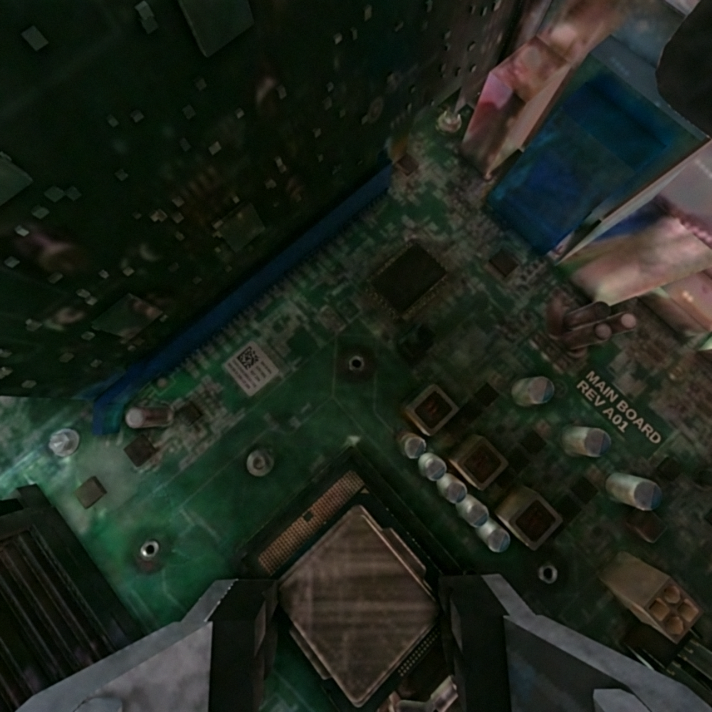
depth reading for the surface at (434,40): 7 cm
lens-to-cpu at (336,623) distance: 7 cm
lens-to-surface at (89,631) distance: 7 cm
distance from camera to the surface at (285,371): 9 cm
